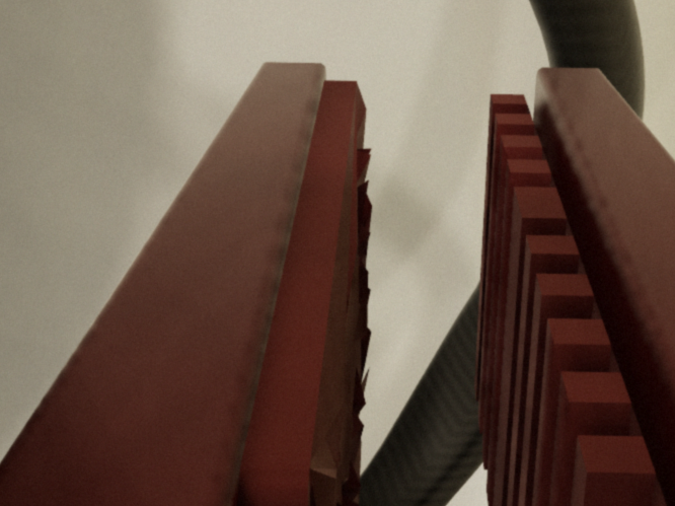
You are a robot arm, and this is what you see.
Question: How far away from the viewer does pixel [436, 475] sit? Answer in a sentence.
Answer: Pixel [436, 475] is at a depth of 0.160 meters.

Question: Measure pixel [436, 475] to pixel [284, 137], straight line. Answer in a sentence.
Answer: The distance separating pixel [436, 475] and pixel [284, 137] is roughly 0.109 meters.

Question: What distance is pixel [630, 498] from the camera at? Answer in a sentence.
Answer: From the lens, pixel [630, 498] is about 0.034 meters away.

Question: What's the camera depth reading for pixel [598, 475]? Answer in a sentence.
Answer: From the lens, pixel [598, 475] is about 0.034 meters away.

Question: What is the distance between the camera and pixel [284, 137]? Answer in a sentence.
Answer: The distance between the lens and pixel [284, 137] is 0.059 meters.

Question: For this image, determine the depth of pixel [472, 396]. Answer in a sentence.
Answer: The z-distance from the camera to pixel [472, 396] is 0.157 meters.

